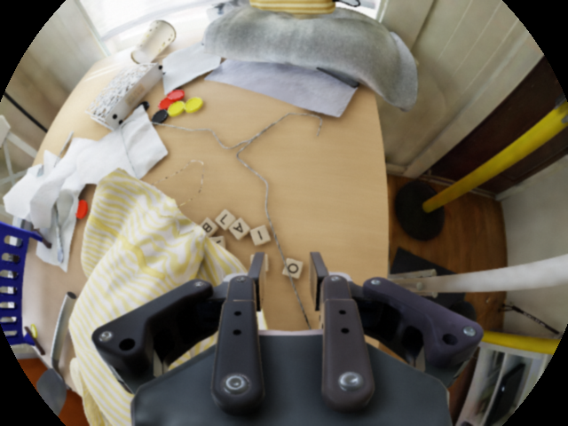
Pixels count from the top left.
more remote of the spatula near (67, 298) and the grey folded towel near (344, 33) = the grey folded towel
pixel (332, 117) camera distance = 285 mm
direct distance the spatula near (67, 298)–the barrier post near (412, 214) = 1283 mm
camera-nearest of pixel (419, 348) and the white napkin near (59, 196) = pixel (419, 348)
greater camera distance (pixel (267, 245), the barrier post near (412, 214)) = the barrier post near (412, 214)
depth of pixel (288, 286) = 220 mm
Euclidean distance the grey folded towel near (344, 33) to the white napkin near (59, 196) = 570 mm
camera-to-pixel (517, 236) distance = 834 mm
